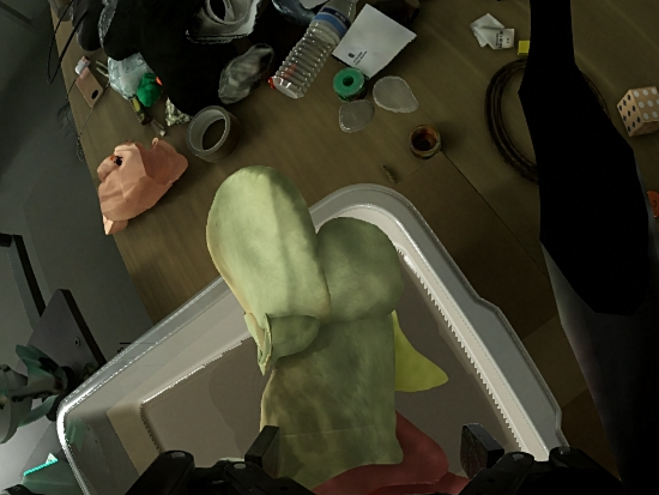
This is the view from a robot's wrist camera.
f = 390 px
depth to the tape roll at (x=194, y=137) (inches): 26
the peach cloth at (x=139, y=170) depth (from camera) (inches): 23
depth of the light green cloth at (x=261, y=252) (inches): 8
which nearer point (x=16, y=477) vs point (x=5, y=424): point (x=5, y=424)
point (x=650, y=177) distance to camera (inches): 18
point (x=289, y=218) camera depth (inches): 7
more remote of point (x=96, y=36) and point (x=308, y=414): point (x=96, y=36)
